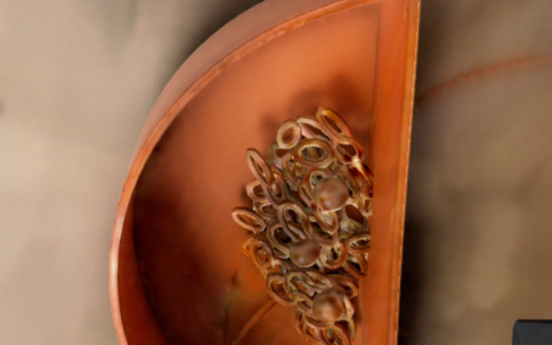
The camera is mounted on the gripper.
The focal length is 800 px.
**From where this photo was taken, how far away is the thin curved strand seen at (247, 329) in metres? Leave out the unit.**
0.159

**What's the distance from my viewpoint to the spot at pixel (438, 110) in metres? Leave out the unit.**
0.151

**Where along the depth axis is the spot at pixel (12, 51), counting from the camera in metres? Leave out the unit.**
0.143

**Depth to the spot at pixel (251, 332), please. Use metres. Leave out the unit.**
0.162

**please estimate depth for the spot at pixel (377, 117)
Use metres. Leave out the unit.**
0.143

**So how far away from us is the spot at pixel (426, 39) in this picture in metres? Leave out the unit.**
0.146

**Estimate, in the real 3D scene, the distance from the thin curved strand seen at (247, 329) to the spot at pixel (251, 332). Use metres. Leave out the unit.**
0.004

